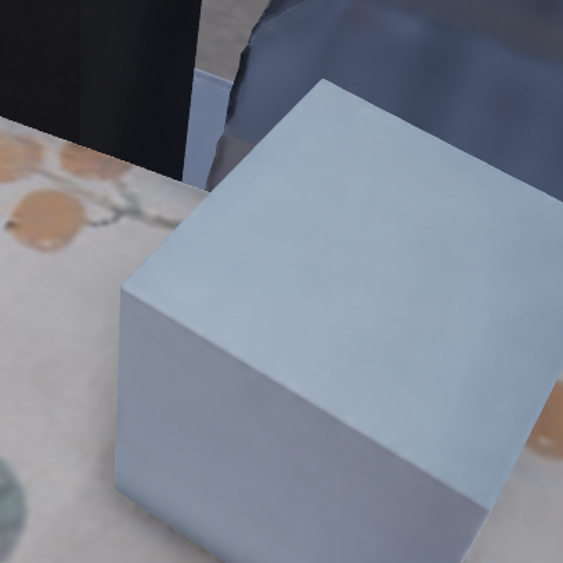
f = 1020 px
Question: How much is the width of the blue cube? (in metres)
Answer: 0.068

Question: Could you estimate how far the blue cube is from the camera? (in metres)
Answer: 0.169

